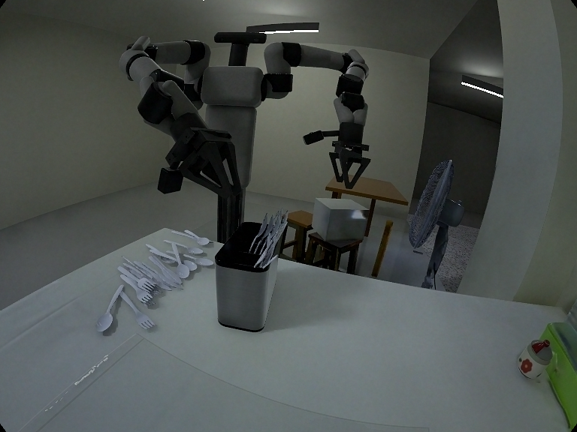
The range from the camera to the small painted jar at (525, 358) is 0.243 meters.
In this image, the depth of the pedestal fan at (452, 213) is roughly 1.039 meters.
In this photo, of the white plastic fork at (141, 318) and the stool at (333, 256), the more distant one is the stool.
The box at (344, 219) appears at a camera distance of 1.498 meters.
The point at (212, 67) appears at a camera distance of 0.656 meters.
From the lens, the point at (291, 53) is about 0.659 meters away.
Between the point at (333, 238) and the point at (219, 226), the one that lies farther from the camera is the point at (333, 238).
